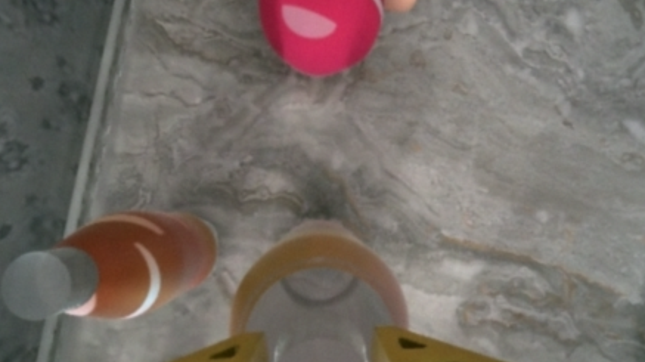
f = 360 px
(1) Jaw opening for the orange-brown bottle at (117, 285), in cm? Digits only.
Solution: 5.0
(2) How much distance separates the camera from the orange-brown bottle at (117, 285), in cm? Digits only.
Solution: 15.6
